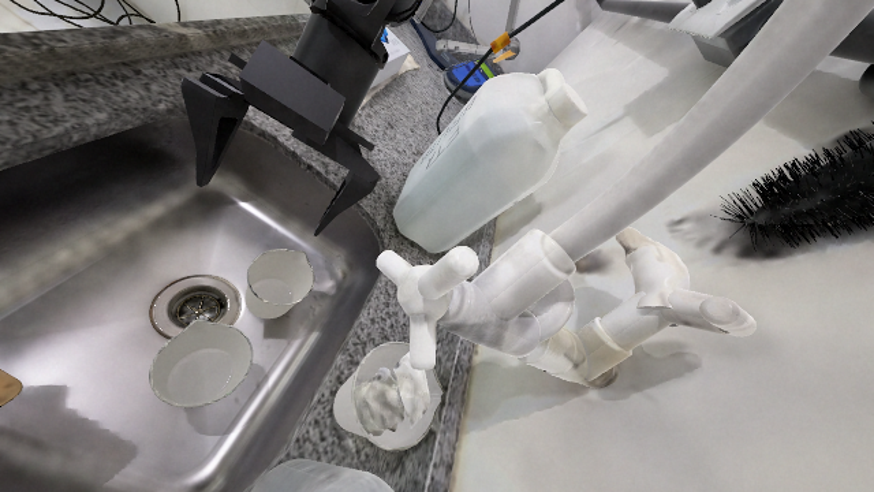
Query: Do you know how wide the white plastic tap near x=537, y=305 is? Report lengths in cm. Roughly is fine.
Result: It's about 6 cm across.
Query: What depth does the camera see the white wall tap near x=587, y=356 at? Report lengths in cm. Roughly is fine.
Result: Estimated at 16 cm.
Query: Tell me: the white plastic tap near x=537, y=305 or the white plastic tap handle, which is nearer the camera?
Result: The white plastic tap handle is closer to the camera.
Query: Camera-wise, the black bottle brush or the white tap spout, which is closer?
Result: The white tap spout is closest.
